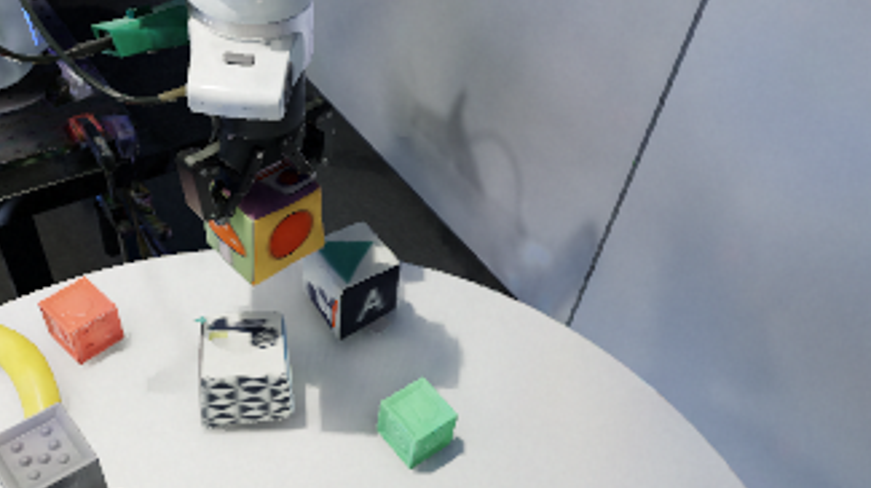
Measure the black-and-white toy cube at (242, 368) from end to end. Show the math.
True span ≈ 10.6 cm
Edges: (238, 311), (247, 420)
Apparent span = √((247 - 238)² + (420 - 311)²) = 109 px
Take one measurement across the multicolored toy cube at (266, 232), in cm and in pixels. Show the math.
True span ≈ 11.0 cm
Edges: (232, 267), (317, 182)
Apparent span = √((317 - 232)² + (267 - 182)²) = 120 px
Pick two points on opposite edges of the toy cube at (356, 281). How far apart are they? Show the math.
True span ≈ 9.9 cm
Edges: (319, 308), (393, 256)
Apparent span = √((393 - 319)² + (308 - 256)²) = 90 px
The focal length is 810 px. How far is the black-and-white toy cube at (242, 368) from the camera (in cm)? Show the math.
Distance = focal length × true span / apparent span = 810 × 10.6 / 109 = 78.8 cm
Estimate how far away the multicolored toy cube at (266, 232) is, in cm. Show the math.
Distance = focal length × true span / apparent span = 810 × 11.0 / 120 = 74.2 cm
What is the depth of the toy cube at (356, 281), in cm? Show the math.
Distance = focal length × true span / apparent span = 810 × 9.9 / 90 = 89.1 cm
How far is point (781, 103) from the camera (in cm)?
117.5
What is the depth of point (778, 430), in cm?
142.4
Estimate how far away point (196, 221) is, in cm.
198.3
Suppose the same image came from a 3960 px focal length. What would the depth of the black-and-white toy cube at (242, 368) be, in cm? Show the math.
Distance = focal length × true span / apparent span = 3960 × 10.6 / 109 = 385.1 cm
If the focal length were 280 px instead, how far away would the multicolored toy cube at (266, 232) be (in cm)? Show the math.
Distance = focal length × true span / apparent span = 280 × 11.0 / 120 = 25.7 cm
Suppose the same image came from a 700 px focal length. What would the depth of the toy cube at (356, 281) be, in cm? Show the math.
Distance = focal length × true span / apparent span = 700 × 9.9 / 90 = 77.0 cm
